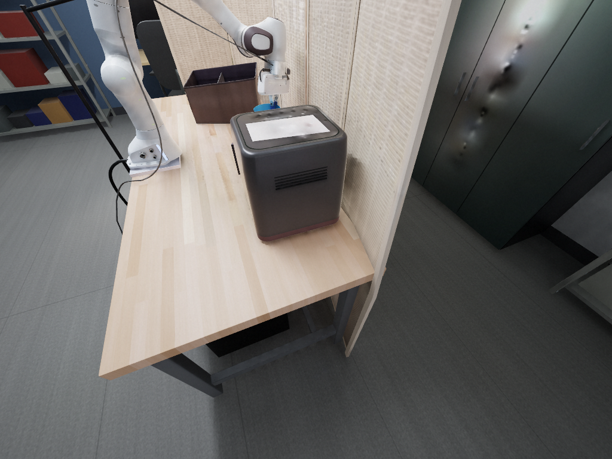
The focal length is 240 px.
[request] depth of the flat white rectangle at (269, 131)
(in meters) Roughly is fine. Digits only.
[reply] 0.6
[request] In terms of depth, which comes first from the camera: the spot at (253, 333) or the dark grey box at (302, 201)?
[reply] dark grey box at (302, 201)
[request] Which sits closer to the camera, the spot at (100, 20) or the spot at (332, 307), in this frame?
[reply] spot at (100, 20)
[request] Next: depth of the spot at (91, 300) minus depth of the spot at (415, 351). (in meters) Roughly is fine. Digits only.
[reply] 0.2
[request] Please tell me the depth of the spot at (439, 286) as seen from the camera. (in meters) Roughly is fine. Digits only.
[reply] 1.5
